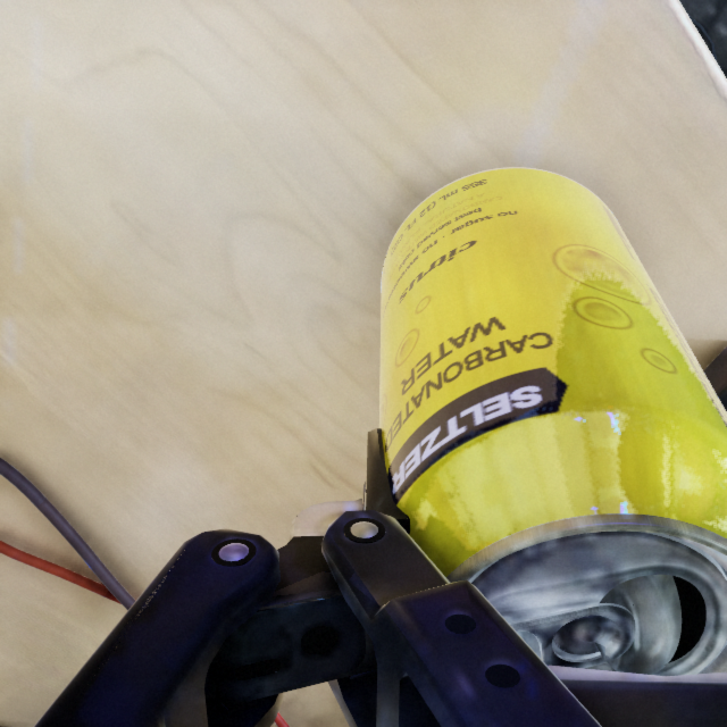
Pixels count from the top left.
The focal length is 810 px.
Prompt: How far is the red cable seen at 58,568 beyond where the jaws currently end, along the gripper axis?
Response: It's 0.119 meters.

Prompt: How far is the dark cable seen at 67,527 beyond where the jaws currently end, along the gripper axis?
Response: It's 0.113 meters.

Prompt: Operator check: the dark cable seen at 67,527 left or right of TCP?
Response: Left, judging by the image.

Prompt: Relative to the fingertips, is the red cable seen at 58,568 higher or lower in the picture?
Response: The red cable seen at 58,568 is lower in the picture.

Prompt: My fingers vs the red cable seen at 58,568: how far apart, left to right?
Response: Roughly 0.158 meters to the left for the red cable seen at 58,568.

